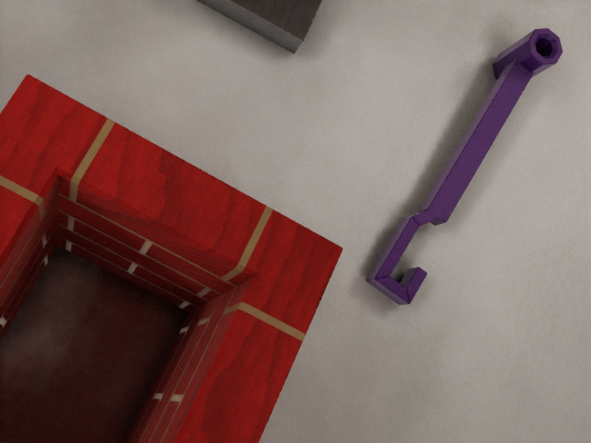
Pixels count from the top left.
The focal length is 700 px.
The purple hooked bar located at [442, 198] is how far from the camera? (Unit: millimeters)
234
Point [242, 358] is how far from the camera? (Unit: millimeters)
137
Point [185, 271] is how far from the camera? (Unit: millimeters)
162
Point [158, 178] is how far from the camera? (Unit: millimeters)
139
